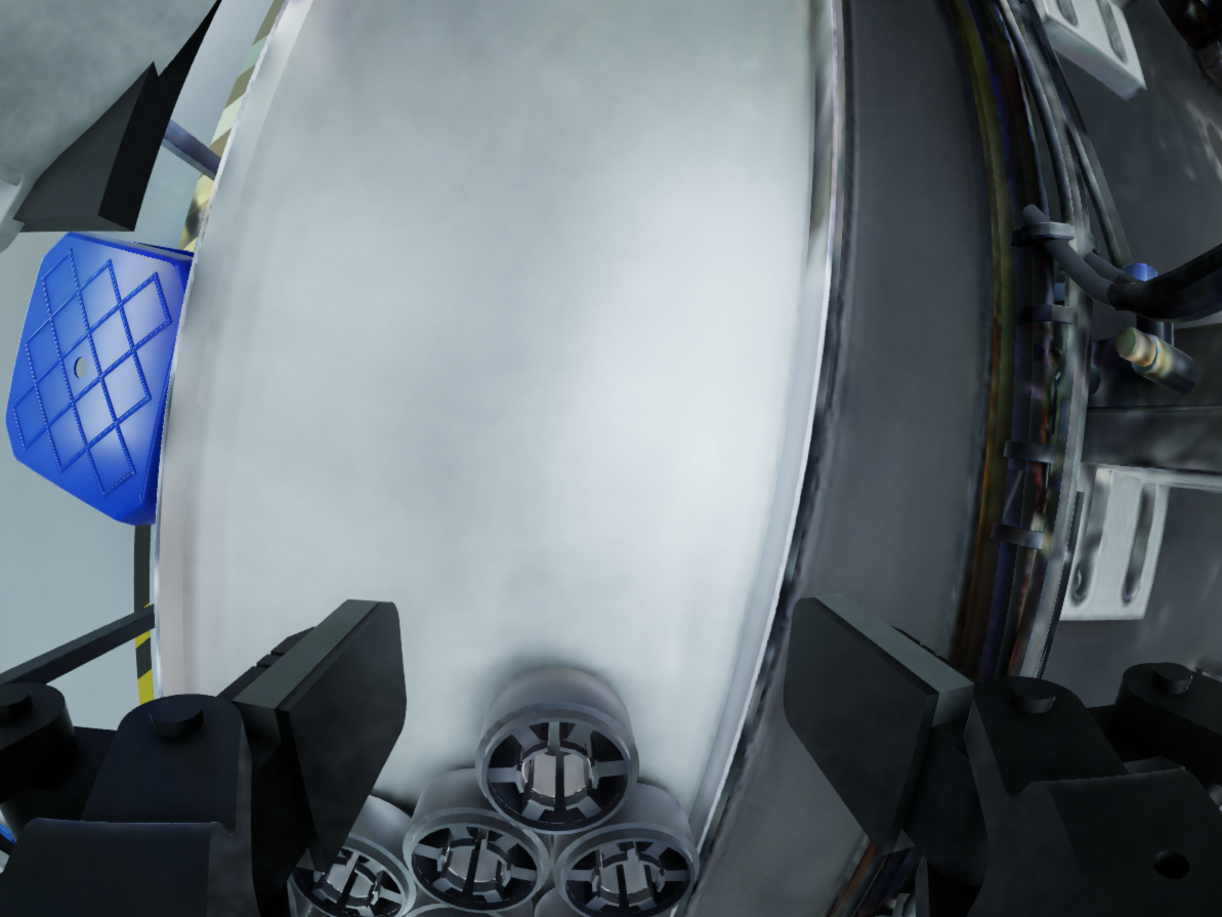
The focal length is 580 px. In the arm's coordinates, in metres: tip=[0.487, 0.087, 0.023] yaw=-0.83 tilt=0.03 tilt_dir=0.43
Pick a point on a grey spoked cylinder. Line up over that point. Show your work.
Grey spoked cylinder: at (590, 783)
Spot straight below the gripper: (586, 582)
Gap right in the image ≈ 0.001 m
Gap up in the image ≈ -0.046 m
Image right, in the arm's axes = (cos(yaw), sin(yaw)) = (cos(-0.83), sin(-0.83)) = (0.675, -0.738)
Image up, in the arm's axes = (-sin(yaw), cos(yaw)) = (0.738, 0.675)
Move = gap right × image right + gap up × image up = 0.001 × (0.675, -0.738) + (-0.046) × (0.738, 0.675) = (-0.033, -0.032) m
Goal = tip + move = (0.487, 0.087) + (-0.033, -0.032) = (0.454, 0.055) m
Length of the move = √((-0.033)² + (-0.032)²) = 0.046 m
Lined up already (within 0.02 m)? 0.046 ≥ 0.02, so no
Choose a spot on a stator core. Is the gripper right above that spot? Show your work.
Stator core: at (448, 808)
Spot straight below the gripper: (586, 582)
Gap right in the image ≈ -0.032 m
Gap up in the image ≈ -0.051 m
Image right, in the arm's axes = (cos(yaw), sin(yaw)) = (cos(-0.83), sin(-0.83)) = (0.675, -0.738)
Image up, in the arm's axes = (-sin(yaw), cos(yaw)) = (0.738, 0.675)
Move = gap right × image right + gap up × image up = -0.032 × (0.675, -0.738) + (-0.051) × (0.738, 0.675) = (-0.059, -0.011) m
Goal = tip + move = (0.487, 0.087) + (-0.059, -0.011) = (0.428, 0.076) m
Length of the move = √((-0.059)² + (-0.011)²) = 0.060 m
Lined up (within 0.02 m)? 0.060 ≥ 0.02, so no
